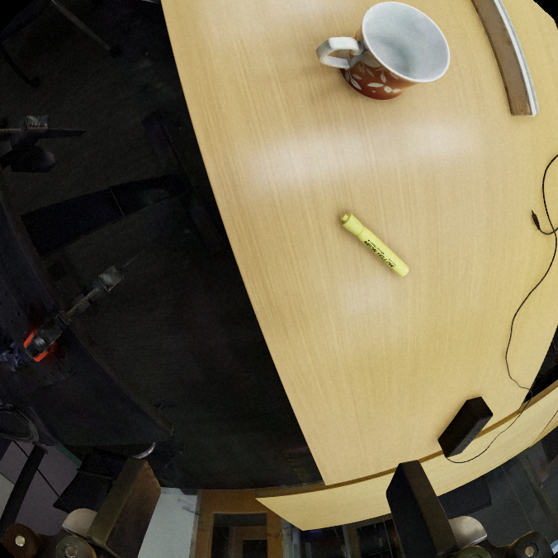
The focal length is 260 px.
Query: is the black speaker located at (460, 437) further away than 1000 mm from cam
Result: nope
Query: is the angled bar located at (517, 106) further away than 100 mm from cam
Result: yep
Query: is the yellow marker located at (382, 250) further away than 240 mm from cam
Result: yep
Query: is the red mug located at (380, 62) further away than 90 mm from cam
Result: yep
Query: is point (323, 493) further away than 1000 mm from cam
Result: nope
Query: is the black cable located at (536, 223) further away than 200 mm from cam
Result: yep
